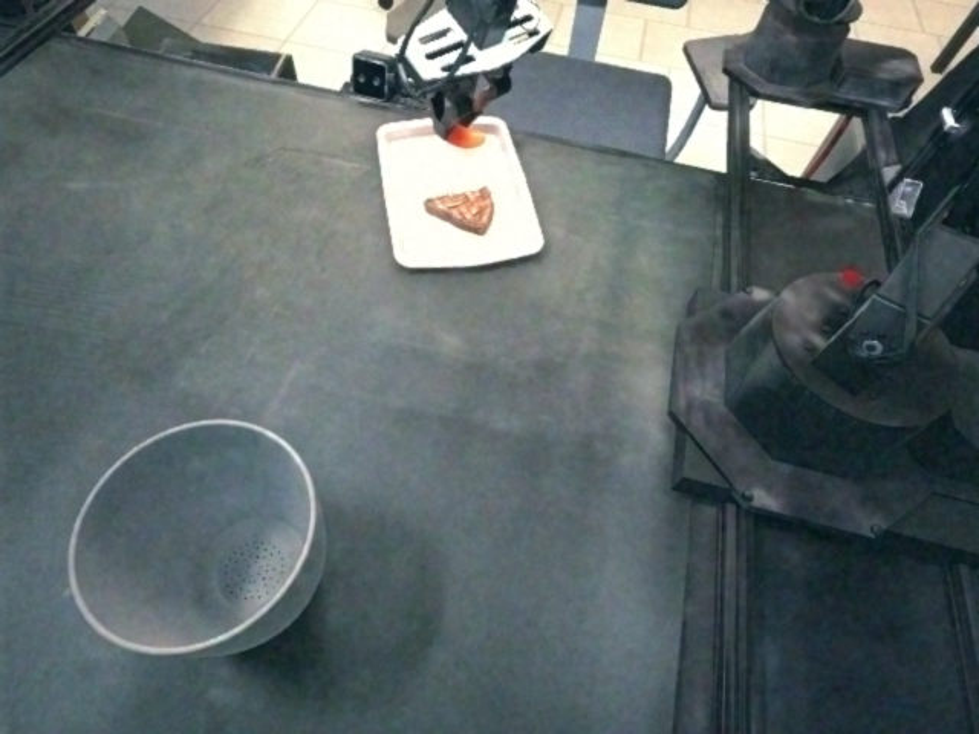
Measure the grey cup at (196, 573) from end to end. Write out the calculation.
Real span ~ 12.7 cm
Edges: (196, 422), (196, 657)
Span in the image = 657 - 422 = 235 px
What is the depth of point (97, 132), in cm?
62.2
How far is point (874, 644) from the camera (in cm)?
39.6
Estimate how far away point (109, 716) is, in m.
0.346
